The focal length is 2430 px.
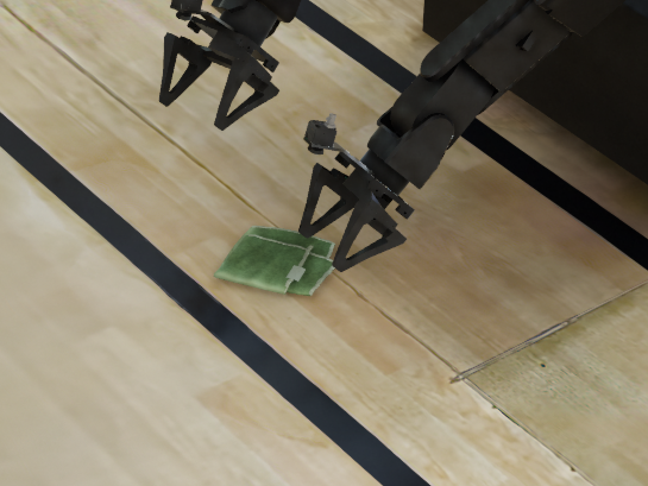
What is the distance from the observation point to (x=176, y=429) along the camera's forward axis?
8.182 feet

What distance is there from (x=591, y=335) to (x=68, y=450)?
58.5cm

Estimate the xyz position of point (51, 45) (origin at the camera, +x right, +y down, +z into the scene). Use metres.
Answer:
(-0.344, -0.249, 3.058)

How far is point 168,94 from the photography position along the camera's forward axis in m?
2.76

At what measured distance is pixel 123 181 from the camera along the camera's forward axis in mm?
2833

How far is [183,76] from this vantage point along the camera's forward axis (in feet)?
9.13

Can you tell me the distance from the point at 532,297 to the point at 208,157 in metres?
0.45

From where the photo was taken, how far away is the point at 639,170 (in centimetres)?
278.1

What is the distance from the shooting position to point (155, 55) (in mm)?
3047

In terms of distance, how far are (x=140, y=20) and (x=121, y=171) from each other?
1.083 ft

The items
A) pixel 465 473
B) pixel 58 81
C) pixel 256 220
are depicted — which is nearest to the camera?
pixel 465 473

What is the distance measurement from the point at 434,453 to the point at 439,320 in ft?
0.70

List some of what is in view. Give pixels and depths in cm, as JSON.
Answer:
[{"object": "green cloth", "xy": [265, 256], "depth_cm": 271.3}]

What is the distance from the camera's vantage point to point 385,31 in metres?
3.10

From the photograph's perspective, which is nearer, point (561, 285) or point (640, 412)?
point (640, 412)

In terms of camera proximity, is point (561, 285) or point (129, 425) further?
point (561, 285)

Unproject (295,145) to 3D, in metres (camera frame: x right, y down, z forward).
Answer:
(-0.034, -0.116, 2.899)

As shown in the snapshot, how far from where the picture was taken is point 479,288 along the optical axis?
2.69 m
